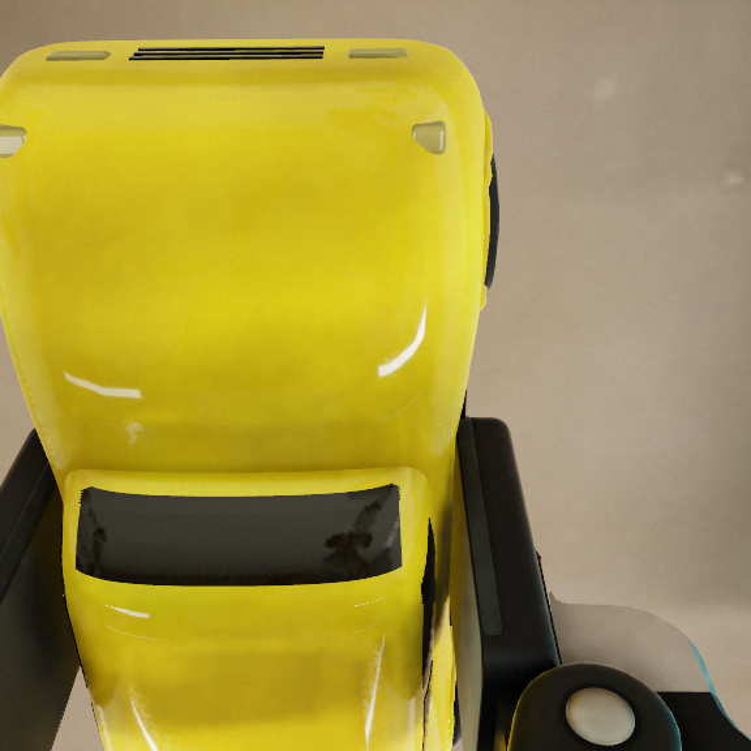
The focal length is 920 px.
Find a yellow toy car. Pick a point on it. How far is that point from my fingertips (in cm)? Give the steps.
Where the fingertips would meet: pixel (277, 472), depth ≈ 11.2 cm
Yellow toy car: pixel (262, 211), depth ≈ 7.2 cm
Forward = object depth - fingertip depth = 7.2 - 11.2 = -4.0 cm
Right of the fingertips ≈ 0.3 cm
Down from the fingertips ≈ -2.5 cm
Distance = √(forward² + right² + down²) = √((-4.0)² + 0.3² + (-2.5)²) = 4.7 cm
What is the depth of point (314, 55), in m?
0.076
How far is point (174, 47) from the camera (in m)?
0.079
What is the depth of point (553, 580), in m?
0.292
